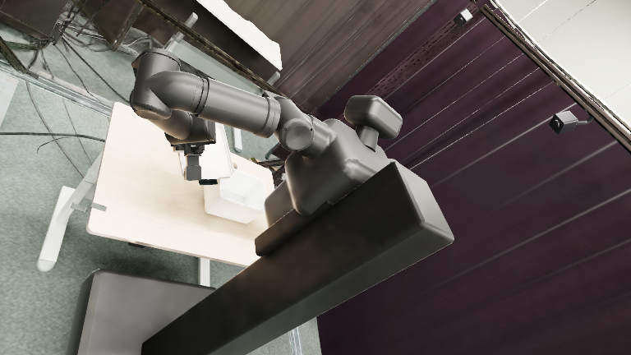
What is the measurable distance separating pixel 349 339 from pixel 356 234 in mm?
1692

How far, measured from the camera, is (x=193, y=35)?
1.964m

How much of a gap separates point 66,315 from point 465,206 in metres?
2.053

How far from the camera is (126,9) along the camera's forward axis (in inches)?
93.76

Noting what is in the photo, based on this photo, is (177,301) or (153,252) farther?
(153,252)

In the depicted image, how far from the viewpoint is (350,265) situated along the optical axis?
2.572 ft

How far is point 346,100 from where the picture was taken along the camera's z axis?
2964 millimetres

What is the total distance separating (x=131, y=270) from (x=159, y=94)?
1.329 m

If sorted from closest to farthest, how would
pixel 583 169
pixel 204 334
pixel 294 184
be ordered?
1. pixel 294 184
2. pixel 204 334
3. pixel 583 169

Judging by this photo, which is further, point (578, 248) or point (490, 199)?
point (490, 199)

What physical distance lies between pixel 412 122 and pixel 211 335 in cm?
209.1

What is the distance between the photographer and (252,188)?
5.238 ft

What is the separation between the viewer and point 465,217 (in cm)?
212.2

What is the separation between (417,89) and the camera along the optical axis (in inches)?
104.83

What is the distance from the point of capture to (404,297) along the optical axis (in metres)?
2.149

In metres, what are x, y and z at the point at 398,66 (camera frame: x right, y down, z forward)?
(0.556, -0.744, 2.414)

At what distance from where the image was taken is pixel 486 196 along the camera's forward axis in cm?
208.8

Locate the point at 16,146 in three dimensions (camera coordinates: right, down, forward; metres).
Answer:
(-1.386, -0.143, 1.664)

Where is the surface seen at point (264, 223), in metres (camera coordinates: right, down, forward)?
(-0.229, 0.211, 1.626)

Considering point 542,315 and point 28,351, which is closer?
point 28,351

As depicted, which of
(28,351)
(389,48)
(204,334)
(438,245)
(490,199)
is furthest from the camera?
(389,48)

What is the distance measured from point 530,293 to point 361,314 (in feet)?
3.212

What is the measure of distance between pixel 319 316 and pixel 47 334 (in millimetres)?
1561
